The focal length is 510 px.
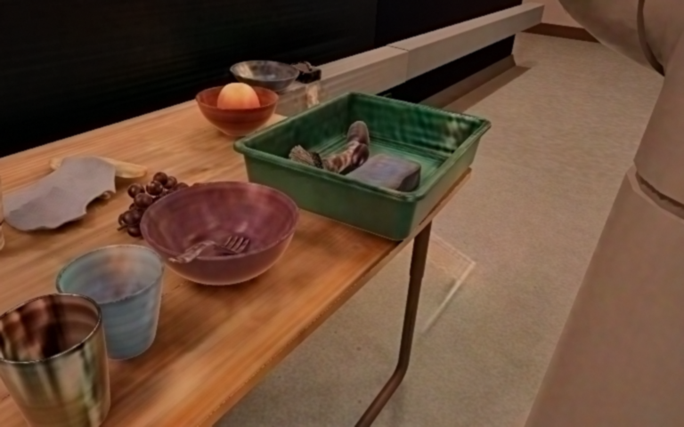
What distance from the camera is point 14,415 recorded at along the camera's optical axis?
1.272 feet

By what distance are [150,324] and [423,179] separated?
0.47 metres

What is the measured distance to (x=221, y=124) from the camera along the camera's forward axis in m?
0.86

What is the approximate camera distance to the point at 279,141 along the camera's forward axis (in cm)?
75.9

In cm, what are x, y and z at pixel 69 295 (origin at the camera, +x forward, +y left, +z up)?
(37.5, 19.9, -6.0)

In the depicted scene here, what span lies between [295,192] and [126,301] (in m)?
0.31

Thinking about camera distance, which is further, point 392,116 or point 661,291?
point 392,116

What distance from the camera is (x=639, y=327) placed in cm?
32.1

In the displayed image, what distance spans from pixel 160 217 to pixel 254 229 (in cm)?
10.4

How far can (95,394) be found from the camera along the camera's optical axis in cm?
36.3

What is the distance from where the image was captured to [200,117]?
978 millimetres

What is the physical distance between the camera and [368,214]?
0.62 metres

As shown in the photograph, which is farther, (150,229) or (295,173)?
(295,173)

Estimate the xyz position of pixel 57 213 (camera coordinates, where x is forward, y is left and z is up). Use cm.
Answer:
(63.4, 35.1, -0.1)

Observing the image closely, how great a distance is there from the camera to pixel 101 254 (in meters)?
0.45

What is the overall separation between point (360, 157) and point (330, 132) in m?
0.14

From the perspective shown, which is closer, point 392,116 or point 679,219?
point 679,219
